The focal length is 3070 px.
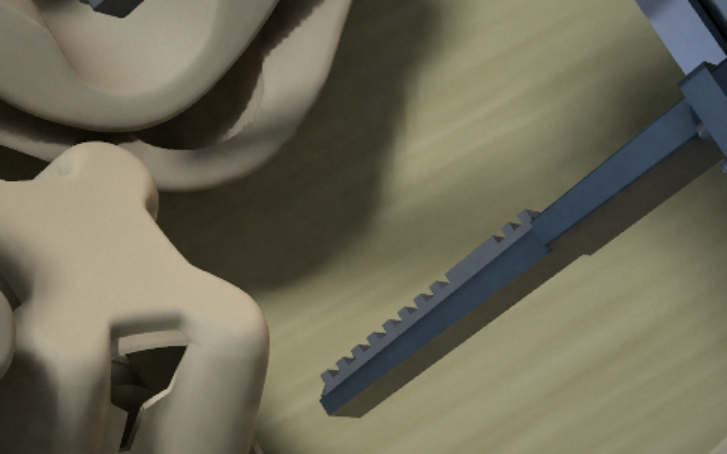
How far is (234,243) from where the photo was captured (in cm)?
71.4

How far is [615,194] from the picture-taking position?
548 millimetres

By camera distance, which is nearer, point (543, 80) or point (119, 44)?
point (119, 44)

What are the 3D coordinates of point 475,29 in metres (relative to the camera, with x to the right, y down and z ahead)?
(0.027, -0.048, 0.750)

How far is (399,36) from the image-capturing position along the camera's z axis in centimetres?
74.4

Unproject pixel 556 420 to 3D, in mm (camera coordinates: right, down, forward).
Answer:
(45, 45, 718)

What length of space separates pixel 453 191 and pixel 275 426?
0.075 metres

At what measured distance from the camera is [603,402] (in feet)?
2.371

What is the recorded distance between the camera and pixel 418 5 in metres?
0.748

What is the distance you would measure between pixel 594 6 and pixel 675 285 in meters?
0.074

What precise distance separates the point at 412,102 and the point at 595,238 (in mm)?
181

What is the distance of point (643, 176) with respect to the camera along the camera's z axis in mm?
546

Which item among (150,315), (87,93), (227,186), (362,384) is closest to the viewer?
(362,384)

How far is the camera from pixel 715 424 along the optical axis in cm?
72.8

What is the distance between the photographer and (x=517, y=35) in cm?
75.2

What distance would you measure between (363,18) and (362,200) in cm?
4.7

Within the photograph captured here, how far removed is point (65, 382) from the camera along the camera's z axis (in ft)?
1.929

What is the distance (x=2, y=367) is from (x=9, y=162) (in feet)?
0.502

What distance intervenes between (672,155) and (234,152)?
15.1cm

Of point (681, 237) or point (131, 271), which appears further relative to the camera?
point (681, 237)

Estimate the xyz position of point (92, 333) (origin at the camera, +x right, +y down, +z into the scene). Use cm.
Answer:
(-5.3, 2.1, 59.7)

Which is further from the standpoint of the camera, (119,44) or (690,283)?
(690,283)

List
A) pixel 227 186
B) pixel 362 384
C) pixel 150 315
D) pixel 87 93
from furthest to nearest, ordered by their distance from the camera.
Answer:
pixel 227 186 > pixel 87 93 > pixel 150 315 > pixel 362 384
